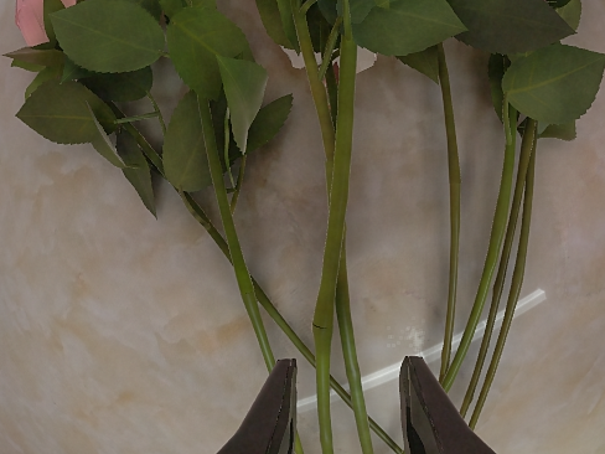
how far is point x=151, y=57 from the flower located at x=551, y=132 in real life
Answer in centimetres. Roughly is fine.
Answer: 17 cm.
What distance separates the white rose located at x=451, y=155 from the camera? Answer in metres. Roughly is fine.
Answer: 0.12 m.
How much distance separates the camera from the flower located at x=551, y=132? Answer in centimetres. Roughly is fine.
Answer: 13 cm.
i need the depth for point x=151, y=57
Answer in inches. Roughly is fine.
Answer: 4 in.
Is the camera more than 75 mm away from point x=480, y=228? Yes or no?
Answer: Yes.
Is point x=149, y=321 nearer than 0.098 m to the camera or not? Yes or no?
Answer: No.
